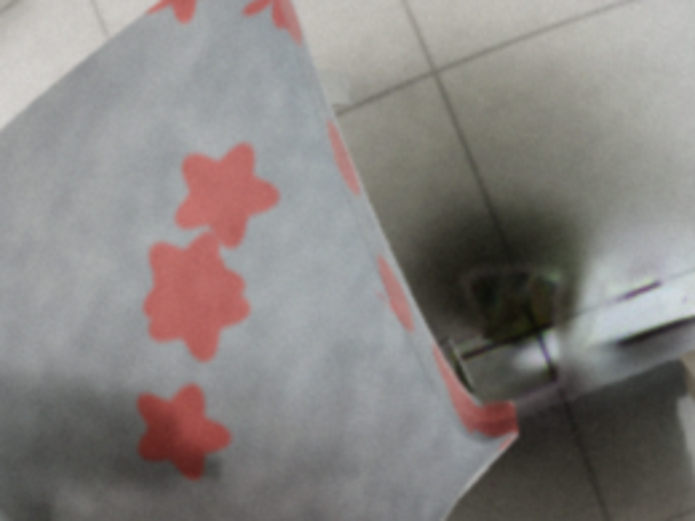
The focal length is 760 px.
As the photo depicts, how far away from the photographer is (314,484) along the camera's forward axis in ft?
1.241

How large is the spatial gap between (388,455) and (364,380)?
42 millimetres

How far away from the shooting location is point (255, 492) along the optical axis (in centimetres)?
37.7

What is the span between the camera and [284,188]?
37.5 centimetres

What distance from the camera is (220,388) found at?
36.9 centimetres

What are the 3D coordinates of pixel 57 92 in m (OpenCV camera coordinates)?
(-0.162, -0.098, 0.399)

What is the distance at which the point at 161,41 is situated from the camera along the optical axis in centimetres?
38.3

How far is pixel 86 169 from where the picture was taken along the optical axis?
0.386m

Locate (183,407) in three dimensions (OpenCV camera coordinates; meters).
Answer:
(-0.084, 0.071, 0.370)

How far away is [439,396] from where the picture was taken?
0.391 m

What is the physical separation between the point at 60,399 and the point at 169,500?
8.1cm

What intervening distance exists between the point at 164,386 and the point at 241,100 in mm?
147

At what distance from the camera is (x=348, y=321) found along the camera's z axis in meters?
0.377

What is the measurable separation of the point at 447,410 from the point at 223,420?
0.387ft

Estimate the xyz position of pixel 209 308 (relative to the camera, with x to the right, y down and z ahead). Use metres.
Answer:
(-0.068, 0.022, 0.369)

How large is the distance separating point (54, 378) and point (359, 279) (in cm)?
17.2

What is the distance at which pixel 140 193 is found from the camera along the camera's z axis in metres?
0.376
